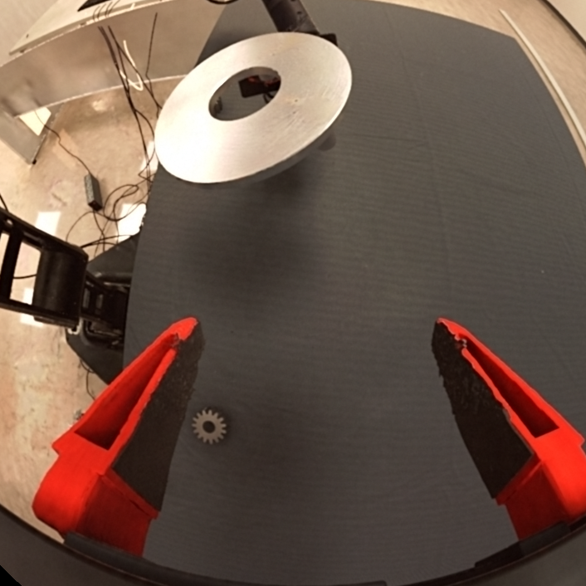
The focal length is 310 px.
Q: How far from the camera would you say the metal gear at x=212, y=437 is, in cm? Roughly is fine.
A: 33cm
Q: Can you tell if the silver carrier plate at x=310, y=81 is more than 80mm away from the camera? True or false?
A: true
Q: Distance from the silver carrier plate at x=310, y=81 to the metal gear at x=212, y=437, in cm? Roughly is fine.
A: 36cm
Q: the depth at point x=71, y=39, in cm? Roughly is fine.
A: 74cm
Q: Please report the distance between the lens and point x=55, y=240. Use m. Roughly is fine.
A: 0.50m
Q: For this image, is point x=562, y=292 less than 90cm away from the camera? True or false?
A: true
